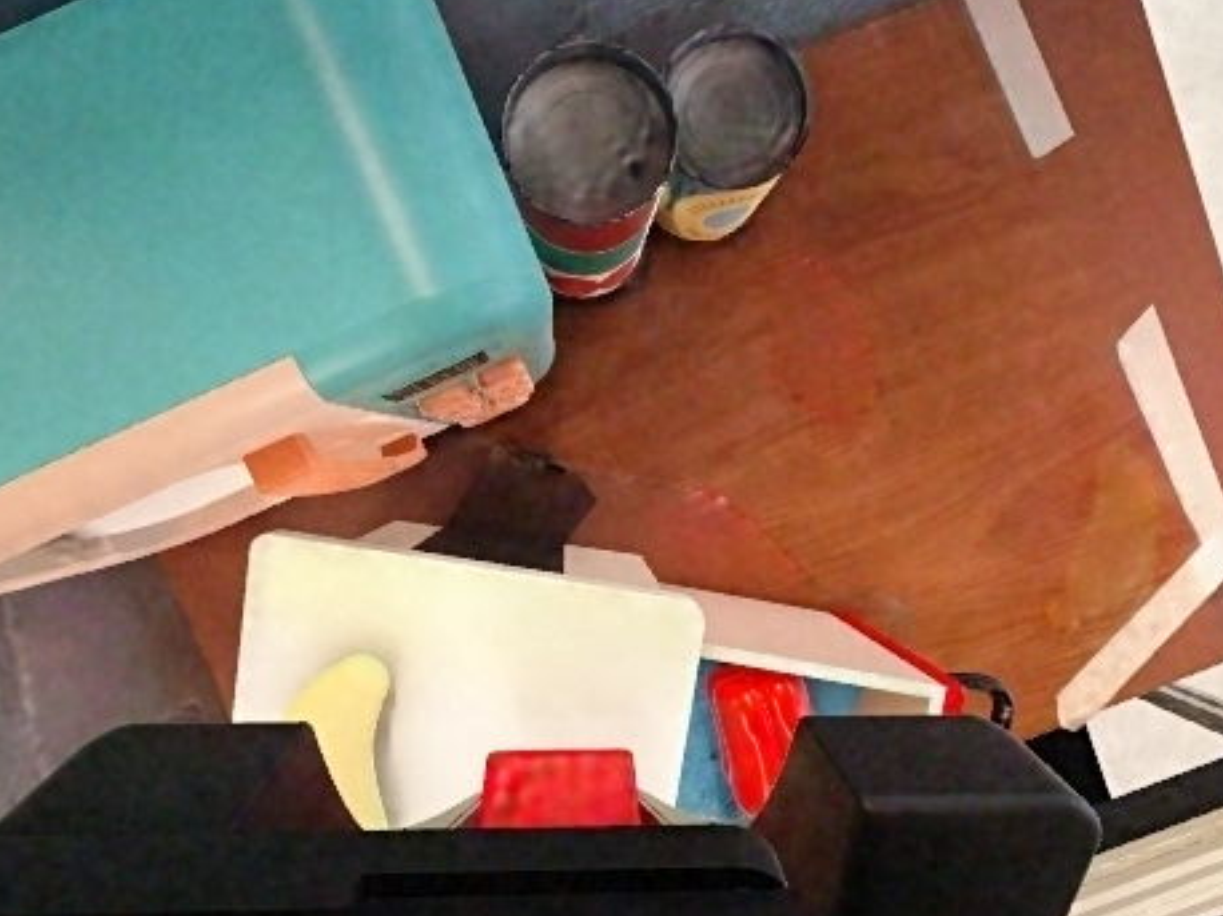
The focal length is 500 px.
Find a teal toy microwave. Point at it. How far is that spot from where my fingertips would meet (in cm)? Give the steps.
Where the fingertips would meet: at (557, 801), depth ~ 14.0 cm
Teal toy microwave: at (145, 177), depth ~ 11.3 cm
Forward = object depth - fingertip depth = 11.3 - 14.0 = -2.7 cm
Right of the fingertips ~ -9.2 cm
Down from the fingertips ~ -15.9 cm
Straight-line distance = sqrt(forward**2 + right**2 + down**2) = sqrt((-2.7)**2 + (-9.2)**2 + (-15.9)**2) = 18.6 cm
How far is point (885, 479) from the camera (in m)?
0.272
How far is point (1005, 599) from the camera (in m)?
0.277
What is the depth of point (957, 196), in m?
0.263
